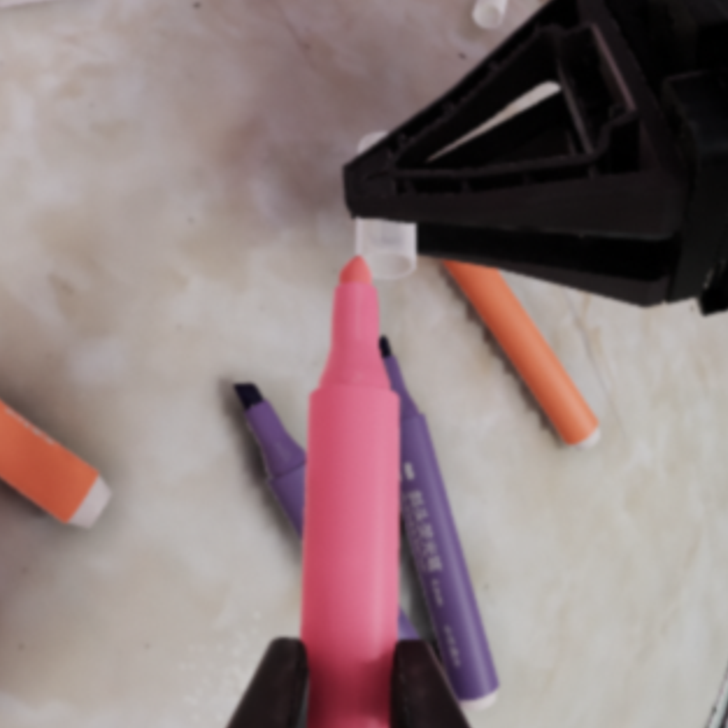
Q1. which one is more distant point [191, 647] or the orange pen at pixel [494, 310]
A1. The orange pen at pixel [494, 310].

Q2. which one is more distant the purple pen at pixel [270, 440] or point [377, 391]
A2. The purple pen at pixel [270, 440].

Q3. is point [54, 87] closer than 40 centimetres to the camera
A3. Yes.

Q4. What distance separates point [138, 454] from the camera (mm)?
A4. 163 millimetres.

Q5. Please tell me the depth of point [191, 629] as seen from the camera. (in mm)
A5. 159 millimetres.

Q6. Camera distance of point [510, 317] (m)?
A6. 0.228 metres.

